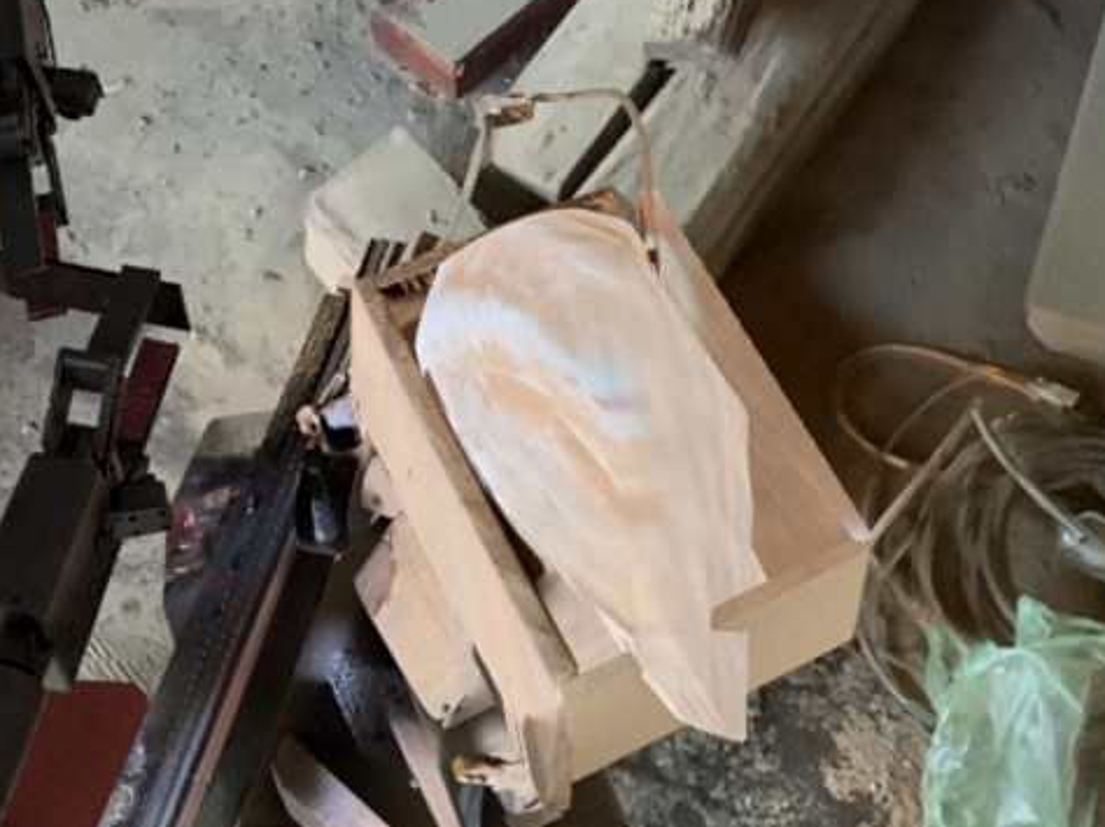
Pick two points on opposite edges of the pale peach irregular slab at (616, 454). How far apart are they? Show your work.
Real size ~ 27.3 cm
Edge pixels: (499, 228), (745, 702)
Size in the image = sqrt((745 - 499)**2 + (702 - 228)**2) = 534 px
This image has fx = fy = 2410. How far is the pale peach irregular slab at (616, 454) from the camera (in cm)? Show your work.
Distance = focal length * real size / size in the image = 2410 * 27.3 / 534 = 123.2 cm
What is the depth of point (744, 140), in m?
2.871
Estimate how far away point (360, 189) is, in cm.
280.3
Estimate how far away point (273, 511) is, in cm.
149.5
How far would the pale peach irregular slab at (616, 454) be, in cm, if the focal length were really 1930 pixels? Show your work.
Distance = focal length * real size / size in the image = 1930 * 27.3 / 534 = 98.7 cm
